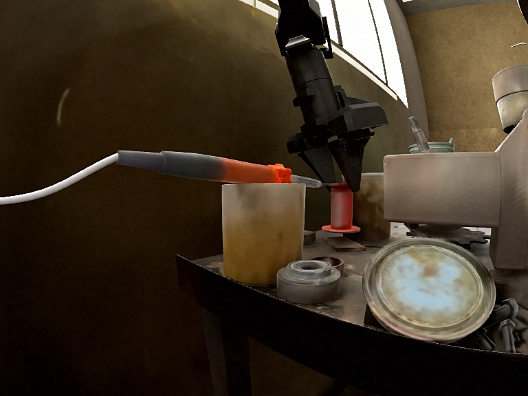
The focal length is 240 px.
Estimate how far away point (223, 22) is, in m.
0.388
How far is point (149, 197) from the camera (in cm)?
32.4
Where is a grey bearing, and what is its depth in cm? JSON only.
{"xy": [312, 275], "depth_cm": 16.5}
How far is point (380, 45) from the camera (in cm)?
91.7
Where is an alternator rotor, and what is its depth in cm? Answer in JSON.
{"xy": [419, 138], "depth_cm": 30.5}
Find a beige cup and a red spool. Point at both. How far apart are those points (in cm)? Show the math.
Beige cup: pixel (247, 243), depth ≈ 19.9 cm
Red spool: pixel (344, 204), depth ≈ 31.8 cm
Offset across the image ≈ 12.4 cm
Depth offset = 31.8 - 19.9 = 11.9 cm
Straight-line distance = √(offset across the image² + depth offset²) = √(12.4² + 11.9²) = 17.2 cm
